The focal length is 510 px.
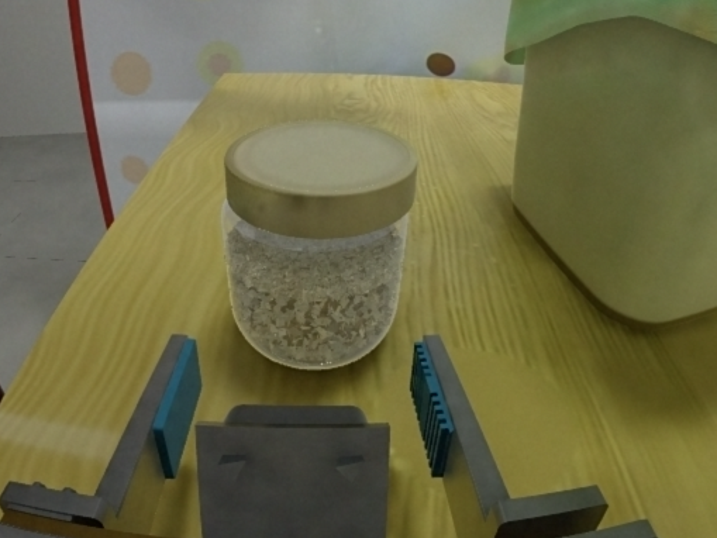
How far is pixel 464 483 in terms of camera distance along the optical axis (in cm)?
12.0

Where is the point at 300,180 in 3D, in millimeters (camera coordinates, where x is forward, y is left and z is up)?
(191, 22, 33)

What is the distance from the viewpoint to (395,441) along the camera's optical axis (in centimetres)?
21.6

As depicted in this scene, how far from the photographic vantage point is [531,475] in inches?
7.95

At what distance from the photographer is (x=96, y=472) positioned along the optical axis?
0.612ft

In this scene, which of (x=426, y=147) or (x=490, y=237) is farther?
(x=426, y=147)

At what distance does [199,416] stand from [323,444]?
0.170 m

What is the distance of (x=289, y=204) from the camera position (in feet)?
0.603

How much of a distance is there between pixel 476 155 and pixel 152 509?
42.9 centimetres

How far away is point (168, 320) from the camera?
0.881 feet

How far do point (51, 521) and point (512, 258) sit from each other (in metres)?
0.307

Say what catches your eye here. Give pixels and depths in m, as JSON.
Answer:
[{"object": "beige jar lid", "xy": [283, 158], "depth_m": 0.207}]

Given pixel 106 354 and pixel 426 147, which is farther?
pixel 426 147

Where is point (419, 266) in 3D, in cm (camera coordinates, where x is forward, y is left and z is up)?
(32.3, -3.8, 0.1)

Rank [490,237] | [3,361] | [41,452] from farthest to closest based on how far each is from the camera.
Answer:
[3,361], [490,237], [41,452]

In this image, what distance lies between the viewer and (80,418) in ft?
0.681

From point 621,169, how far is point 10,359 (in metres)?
1.418

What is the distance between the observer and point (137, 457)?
11.4 cm
